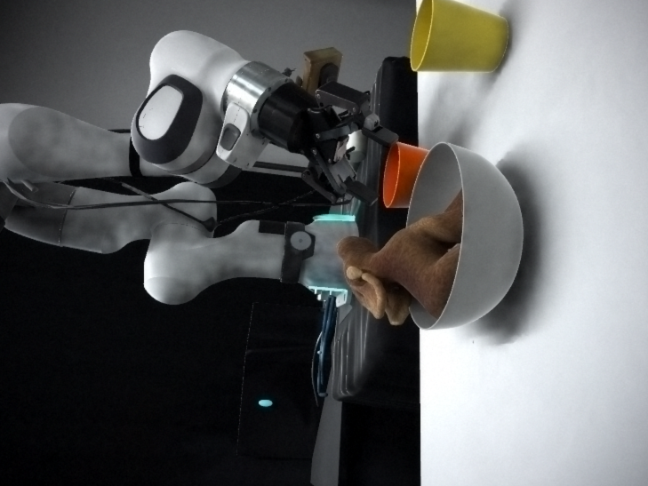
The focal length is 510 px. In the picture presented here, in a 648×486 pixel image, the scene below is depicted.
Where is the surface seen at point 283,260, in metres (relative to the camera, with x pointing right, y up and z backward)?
(-0.075, -0.032, -0.953)

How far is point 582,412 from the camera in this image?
1.056ft

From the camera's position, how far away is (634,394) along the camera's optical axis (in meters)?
0.277

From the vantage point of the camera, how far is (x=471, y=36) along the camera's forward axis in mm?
474

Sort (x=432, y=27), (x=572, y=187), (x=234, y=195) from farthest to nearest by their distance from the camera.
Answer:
(x=234, y=195) > (x=432, y=27) > (x=572, y=187)

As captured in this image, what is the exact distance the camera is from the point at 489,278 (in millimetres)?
385

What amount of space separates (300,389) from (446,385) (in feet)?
4.502

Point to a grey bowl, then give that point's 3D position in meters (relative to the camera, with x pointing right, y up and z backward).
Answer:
(483, 181), at (0.126, 0.048, -0.389)

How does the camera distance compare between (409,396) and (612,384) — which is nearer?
(612,384)

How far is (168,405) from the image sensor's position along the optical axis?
2.167 metres

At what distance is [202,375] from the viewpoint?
2.211 m

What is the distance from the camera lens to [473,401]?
0.494m

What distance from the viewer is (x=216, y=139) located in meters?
0.665

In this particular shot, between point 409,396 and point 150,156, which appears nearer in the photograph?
point 150,156

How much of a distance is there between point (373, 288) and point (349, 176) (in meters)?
0.186

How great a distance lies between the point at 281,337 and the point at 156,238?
102.2cm

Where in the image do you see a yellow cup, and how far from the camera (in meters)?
(456, 33), 0.470 meters

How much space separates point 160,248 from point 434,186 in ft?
1.879

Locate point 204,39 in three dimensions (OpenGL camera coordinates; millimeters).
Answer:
(-150, 258, -637)
